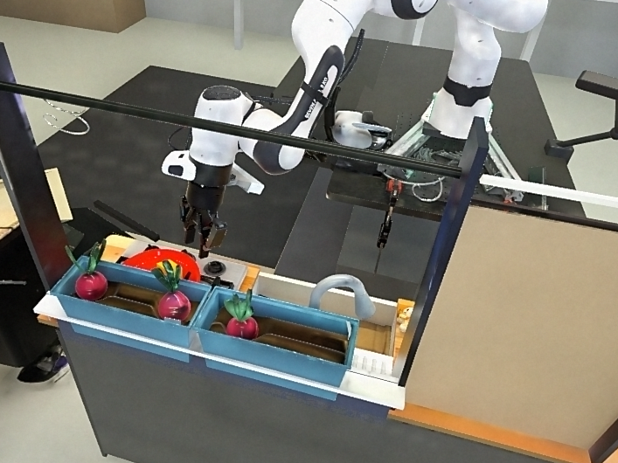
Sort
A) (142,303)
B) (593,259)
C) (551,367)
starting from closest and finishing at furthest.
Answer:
(593,259)
(551,367)
(142,303)

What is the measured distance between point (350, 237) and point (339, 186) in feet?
2.385

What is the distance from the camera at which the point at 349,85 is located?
1669 mm

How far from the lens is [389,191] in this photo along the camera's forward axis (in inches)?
45.76

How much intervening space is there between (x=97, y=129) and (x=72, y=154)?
271 millimetres

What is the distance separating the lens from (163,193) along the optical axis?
2.228 meters

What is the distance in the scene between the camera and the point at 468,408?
87.2 centimetres

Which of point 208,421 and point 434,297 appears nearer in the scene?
point 434,297

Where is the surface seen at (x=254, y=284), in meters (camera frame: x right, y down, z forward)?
(-0.127, 0.121, 1.111)

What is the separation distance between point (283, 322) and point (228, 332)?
0.320 feet

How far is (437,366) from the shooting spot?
81.8 centimetres

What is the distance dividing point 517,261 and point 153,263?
74.8cm

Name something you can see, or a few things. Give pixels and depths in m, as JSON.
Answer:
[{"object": "radish plant", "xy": [242, 322], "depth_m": 0.795}, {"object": "grey faucet", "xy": [364, 309], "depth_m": 0.869}]

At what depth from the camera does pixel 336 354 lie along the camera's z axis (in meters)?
0.790

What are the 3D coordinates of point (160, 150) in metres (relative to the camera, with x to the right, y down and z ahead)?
(-0.799, -0.435, 2.507)

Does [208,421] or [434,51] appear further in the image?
[434,51]

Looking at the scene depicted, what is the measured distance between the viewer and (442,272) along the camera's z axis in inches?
25.42

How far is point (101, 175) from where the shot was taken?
229.4 cm
